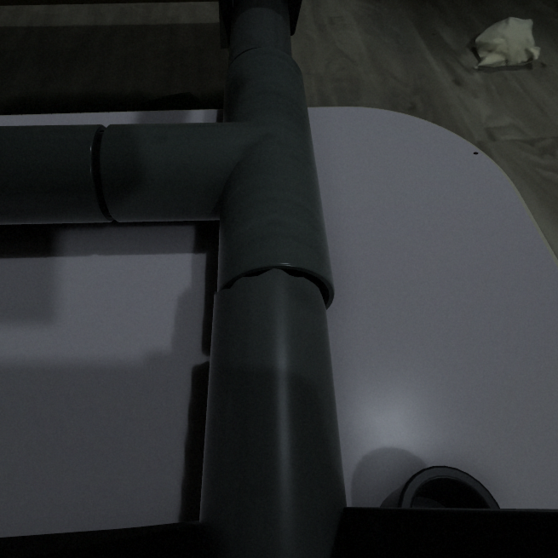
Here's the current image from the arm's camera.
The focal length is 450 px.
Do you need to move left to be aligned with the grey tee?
Yes
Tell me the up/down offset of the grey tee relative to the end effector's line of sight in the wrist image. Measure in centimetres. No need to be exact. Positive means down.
-9
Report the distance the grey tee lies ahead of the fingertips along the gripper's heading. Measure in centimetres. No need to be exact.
4
